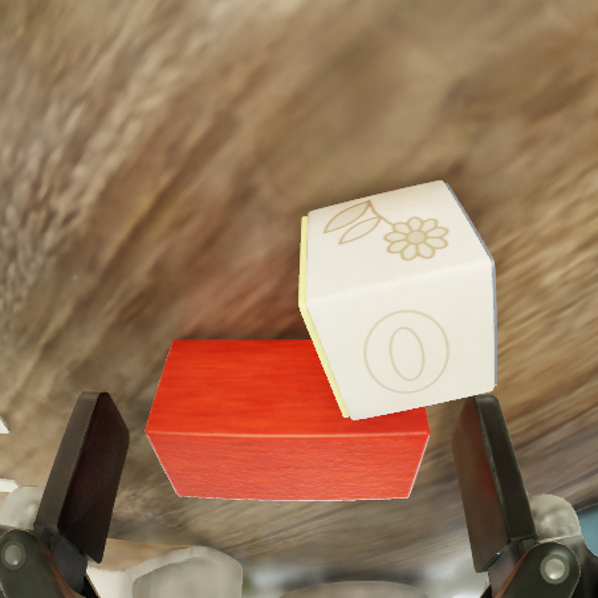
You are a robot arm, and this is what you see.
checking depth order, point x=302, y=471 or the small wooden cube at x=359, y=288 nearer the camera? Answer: the small wooden cube at x=359, y=288
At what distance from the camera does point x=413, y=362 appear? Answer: 2.8 in
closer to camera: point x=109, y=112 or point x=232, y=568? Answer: point x=109, y=112
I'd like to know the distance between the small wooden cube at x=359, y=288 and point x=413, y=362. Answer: 0.7 in
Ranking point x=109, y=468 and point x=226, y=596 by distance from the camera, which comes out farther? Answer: point x=226, y=596
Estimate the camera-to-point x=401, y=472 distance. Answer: 3.8 in
